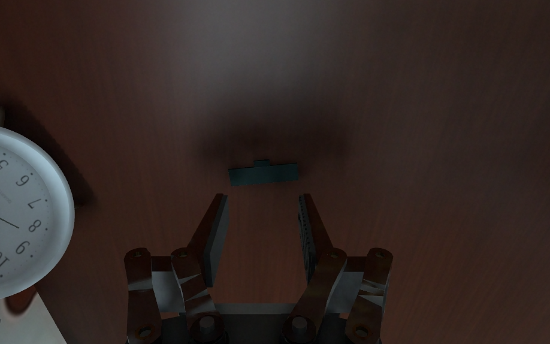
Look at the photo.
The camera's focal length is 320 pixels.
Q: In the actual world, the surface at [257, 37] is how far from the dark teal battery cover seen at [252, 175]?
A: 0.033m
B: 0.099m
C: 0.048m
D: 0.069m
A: B
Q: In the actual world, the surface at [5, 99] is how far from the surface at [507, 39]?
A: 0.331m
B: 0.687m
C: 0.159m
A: A
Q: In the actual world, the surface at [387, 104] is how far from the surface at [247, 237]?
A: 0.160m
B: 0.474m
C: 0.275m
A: A
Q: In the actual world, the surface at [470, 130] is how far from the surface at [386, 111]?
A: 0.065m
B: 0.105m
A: A
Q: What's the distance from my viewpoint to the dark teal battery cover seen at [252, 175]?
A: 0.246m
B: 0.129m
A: A
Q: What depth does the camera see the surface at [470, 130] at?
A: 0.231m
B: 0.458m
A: A
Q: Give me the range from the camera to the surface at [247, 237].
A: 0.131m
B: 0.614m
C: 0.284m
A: C
